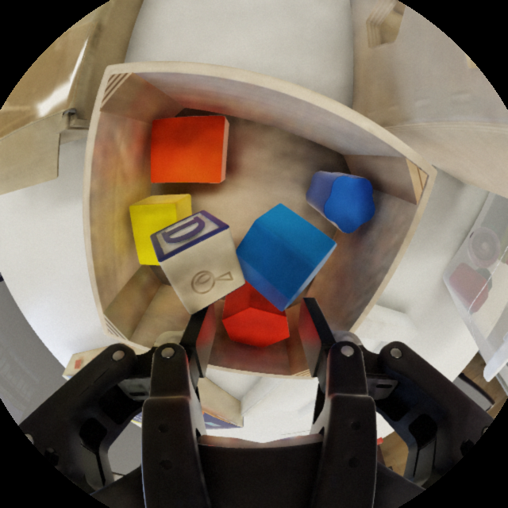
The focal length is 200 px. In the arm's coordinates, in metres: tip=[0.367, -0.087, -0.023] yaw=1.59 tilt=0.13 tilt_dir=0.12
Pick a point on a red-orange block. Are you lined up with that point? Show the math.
Red-orange block: pixel (191, 153)
Where the gripper would land: (255, 274)
Offset right in the image ≈ -0.031 m
Offset up in the image ≈ 0.080 m
Image right, in the arm's axes = (cos(yaw), sin(yaw)) = (cos(1.59), sin(1.59)) = (-0.019, 1.000)
Image up, in the arm's axes = (-sin(yaw), cos(yaw)) = (-1.000, -0.019)
Move = offset right × image right + offset up × image up = -0.031 × (-0.019, 1.000) + 0.080 × (-1.000, -0.019) = (-0.079, -0.033) m
Goal = tip + move = (0.367, -0.087) + (-0.079, -0.033) = (0.288, -0.120) m
Distance to move = √((-0.079)² + (-0.033)²) = 0.086 m
Lined up (within 0.02 m)? 0.086 ≥ 0.02, so no
